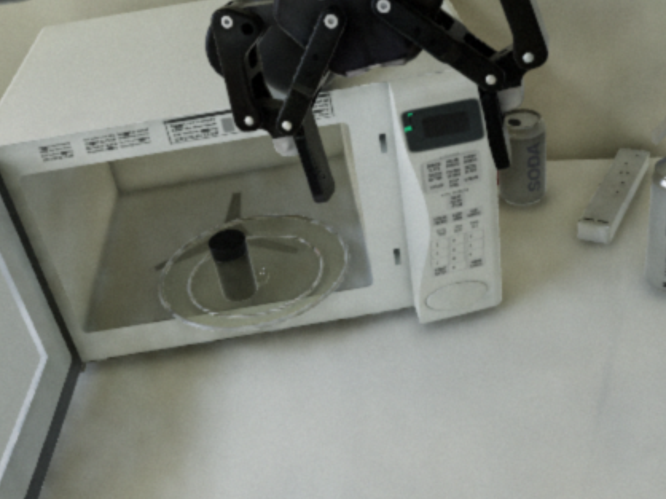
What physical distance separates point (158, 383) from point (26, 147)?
30.7 centimetres

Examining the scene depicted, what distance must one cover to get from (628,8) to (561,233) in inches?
12.54

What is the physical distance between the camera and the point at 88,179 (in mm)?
1148

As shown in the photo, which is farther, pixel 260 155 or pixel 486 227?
pixel 260 155

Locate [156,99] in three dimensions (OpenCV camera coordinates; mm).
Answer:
(-184, -156, 909)

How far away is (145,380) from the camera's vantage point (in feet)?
3.331

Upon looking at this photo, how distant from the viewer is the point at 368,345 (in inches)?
39.60

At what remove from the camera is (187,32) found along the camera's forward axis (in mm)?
1065

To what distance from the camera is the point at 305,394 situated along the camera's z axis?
0.954m

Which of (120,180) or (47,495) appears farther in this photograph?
(120,180)

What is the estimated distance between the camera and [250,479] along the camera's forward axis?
866mm

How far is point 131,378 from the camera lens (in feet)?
3.352

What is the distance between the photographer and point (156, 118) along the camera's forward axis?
2.851ft

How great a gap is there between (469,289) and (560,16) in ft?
1.447

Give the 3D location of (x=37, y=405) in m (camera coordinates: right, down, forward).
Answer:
(-0.305, 0.161, 0.893)

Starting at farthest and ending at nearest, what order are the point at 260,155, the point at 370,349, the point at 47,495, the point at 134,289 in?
the point at 260,155 > the point at 134,289 > the point at 370,349 > the point at 47,495

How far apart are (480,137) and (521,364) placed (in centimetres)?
25.5
